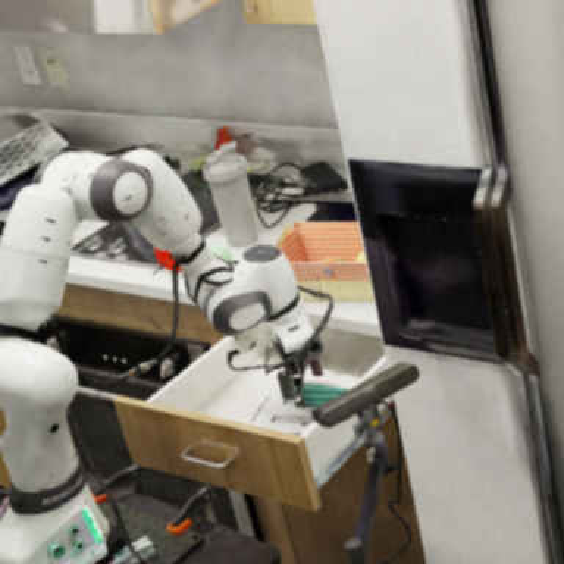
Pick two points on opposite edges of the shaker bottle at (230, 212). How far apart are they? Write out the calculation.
Physical size ≈ 8.0 cm
Edge pixels: (218, 216), (253, 207)
Size in pixels = √((253 − 218)² + (216 − 207)²) = 36 px
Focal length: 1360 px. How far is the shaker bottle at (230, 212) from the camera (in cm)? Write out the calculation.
Distance = focal length × physical size ÷ size in pixels = 1360 × 8.0 ÷ 36 = 302.2 cm
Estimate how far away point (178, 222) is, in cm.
231.5
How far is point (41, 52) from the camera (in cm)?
376.1
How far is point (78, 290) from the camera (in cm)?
315.0
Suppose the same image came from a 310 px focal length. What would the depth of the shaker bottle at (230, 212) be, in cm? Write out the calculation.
Distance = focal length × physical size ÷ size in pixels = 310 × 8.0 ÷ 36 = 68.9 cm
